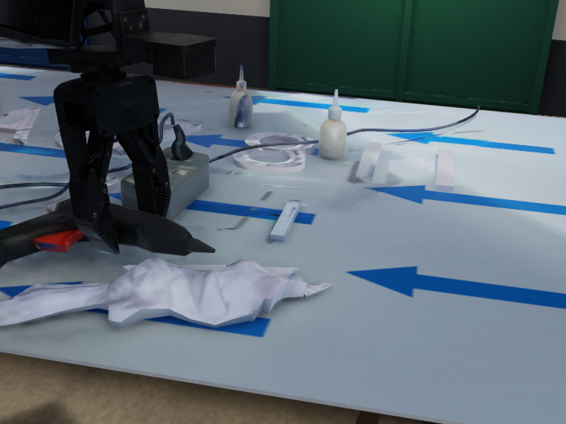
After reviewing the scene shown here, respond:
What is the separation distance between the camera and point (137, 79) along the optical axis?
0.67m

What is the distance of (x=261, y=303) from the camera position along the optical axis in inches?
25.56

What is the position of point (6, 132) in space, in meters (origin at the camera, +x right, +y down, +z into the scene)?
(-0.431, -0.124, 1.109)

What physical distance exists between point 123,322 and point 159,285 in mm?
46

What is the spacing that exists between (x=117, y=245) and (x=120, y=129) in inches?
4.51

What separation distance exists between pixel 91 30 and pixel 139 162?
14.1 centimetres

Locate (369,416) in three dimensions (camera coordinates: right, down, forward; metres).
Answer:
(0.182, 0.431, 1.465)

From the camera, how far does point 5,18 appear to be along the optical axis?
540 millimetres

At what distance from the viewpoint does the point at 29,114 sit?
117.1 cm

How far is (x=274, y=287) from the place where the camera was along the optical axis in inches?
25.86

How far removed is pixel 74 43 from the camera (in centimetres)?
59.3

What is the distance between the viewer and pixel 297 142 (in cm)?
105.6

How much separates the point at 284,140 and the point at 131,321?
0.54 metres

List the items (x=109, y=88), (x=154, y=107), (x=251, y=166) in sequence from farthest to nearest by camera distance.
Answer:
(x=251, y=166)
(x=154, y=107)
(x=109, y=88)

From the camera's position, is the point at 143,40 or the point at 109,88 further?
the point at 109,88

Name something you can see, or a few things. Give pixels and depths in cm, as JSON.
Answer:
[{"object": "white cloth", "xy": [150, 295], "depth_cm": 64.6}, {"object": "glue bottle", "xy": [327, 137], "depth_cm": 102.9}]

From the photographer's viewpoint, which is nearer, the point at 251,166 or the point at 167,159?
the point at 167,159

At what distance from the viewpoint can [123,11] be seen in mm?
613
